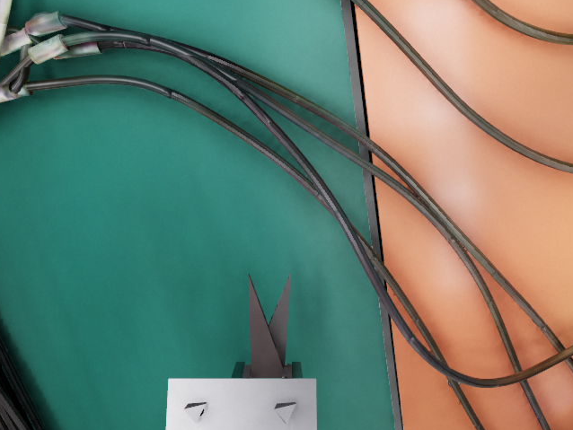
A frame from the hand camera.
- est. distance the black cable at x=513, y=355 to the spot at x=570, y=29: 6 inches
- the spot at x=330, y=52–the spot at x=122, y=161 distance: 4 inches
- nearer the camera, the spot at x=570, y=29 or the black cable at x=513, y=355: the spot at x=570, y=29
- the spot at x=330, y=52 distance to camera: 9 inches
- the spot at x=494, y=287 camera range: 9 inches
